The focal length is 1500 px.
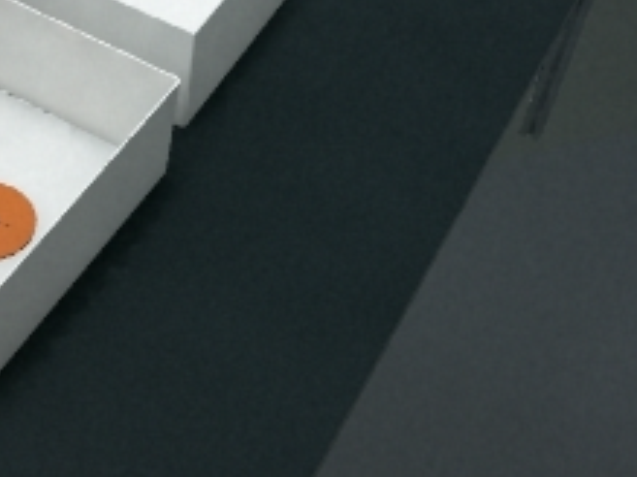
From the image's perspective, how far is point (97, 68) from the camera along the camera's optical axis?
1.626m

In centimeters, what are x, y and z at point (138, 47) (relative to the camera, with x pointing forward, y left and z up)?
(168.1, 20.4, 21.5)

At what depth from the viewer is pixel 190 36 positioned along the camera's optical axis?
5.364 ft

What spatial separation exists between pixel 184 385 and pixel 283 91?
1.463ft

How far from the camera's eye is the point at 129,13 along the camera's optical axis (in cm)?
165.1

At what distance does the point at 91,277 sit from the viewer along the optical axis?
1.577m

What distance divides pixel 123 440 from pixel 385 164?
0.486 metres

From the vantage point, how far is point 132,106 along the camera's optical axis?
1.640 meters

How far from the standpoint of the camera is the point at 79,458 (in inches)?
56.58

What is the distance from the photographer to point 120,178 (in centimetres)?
154.8

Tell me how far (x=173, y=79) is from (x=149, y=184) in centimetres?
13.3

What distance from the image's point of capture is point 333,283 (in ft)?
5.327

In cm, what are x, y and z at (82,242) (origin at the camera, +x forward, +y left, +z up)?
(153.3, 24.2, -0.5)

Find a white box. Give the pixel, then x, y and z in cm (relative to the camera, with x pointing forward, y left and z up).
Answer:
(39, 126), at (169.8, 31.9, 12.8)

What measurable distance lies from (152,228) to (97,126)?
0.479 feet
